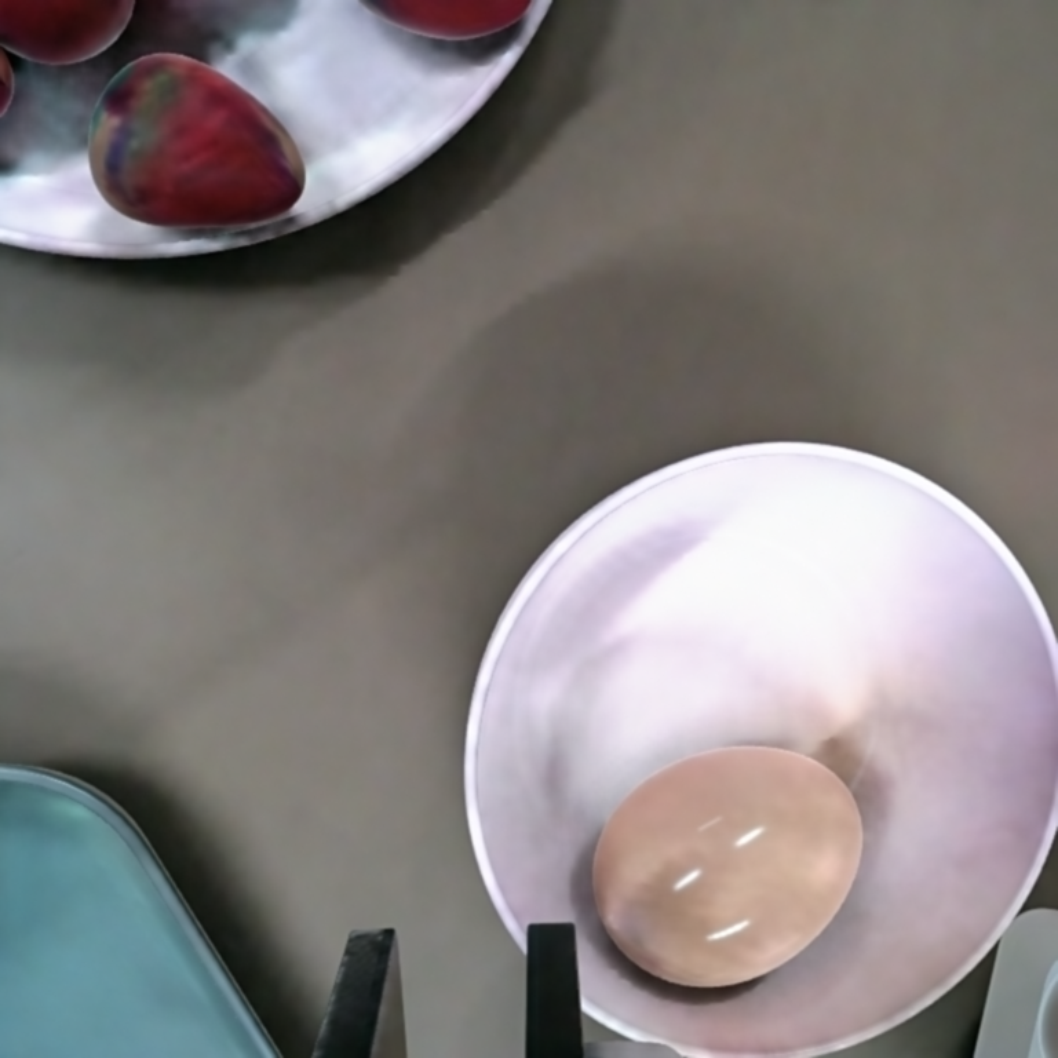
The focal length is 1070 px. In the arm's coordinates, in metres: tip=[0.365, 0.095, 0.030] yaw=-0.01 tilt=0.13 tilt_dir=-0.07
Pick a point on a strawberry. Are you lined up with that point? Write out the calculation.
Strawberry: at (225, 152)
Where the gripper would land: (432, 803)
Offset right in the picture ≈ -0.033 m
Offset up in the picture ≈ 0.131 m
Picture right, in the arm's axes = (cos(yaw), sin(yaw)) = (cos(-0.01), sin(-0.01)) = (1.000, -0.010)
Picture up, in the arm's axes = (-sin(yaw), cos(yaw)) = (0.010, 1.000)
Move = offset right × picture right + offset up × picture up = -0.033 × (1.000, -0.010) + 0.131 × (0.010, 1.000) = (-0.032, 0.131) m
Goal = tip + move = (0.365, 0.095) + (-0.032, 0.131) = (0.333, 0.226) m
Length of the move = √((-0.032)² + 0.131²) = 0.135 m
Lined up (within 0.02 m)? 0.135 ≥ 0.02, so no
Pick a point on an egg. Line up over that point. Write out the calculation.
Egg: at (690, 875)
Where the gripper would land: (432, 803)
Offset right in the picture ≈ 0.045 m
Offset up in the picture ≈ -0.002 m
Picture right, in the arm's axes = (cos(yaw), sin(yaw)) = (cos(-0.01), sin(-0.01)) = (1.000, -0.010)
Picture up, in the arm's axes = (-sin(yaw), cos(yaw)) = (0.010, 1.000)
Move = offset right × picture right + offset up × picture up = 0.045 × (1.000, -0.010) + (-0.002) × (0.010, 1.000) = (0.045, -0.002) m
Goal = tip + move = (0.365, 0.095) + (0.045, -0.002) = (0.410, 0.093) m
Length of the move = √(0.045² + (-0.002)²) = 0.045 m
Already lined up (within 0.02 m)? 0.045 ≥ 0.02, so no
